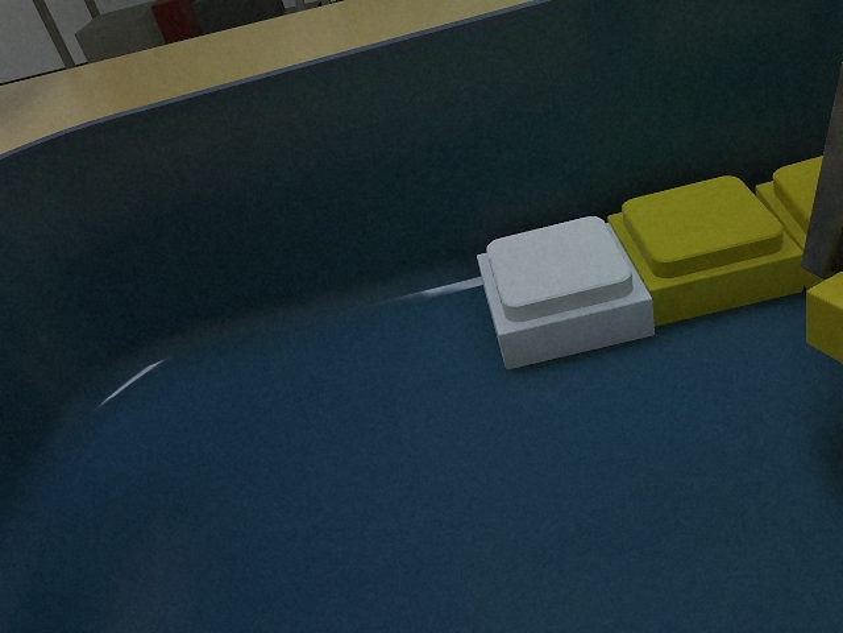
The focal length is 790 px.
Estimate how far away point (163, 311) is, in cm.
19.4
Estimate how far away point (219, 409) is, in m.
0.176
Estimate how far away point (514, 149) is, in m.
0.183
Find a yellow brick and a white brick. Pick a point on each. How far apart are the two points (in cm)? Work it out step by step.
Yellow brick: pixel (673, 244), depth: about 16.1 cm
White brick: pixel (536, 318), depth: about 15.9 cm
Offset across the image: about 3.2 cm
Depth offset = 16.1 - 15.9 = 0.2 cm
Straight-line distance = sqrt(offset across the image^2 + depth offset^2) = sqrt(3.2^2 + 0.2^2) = 3.2 cm
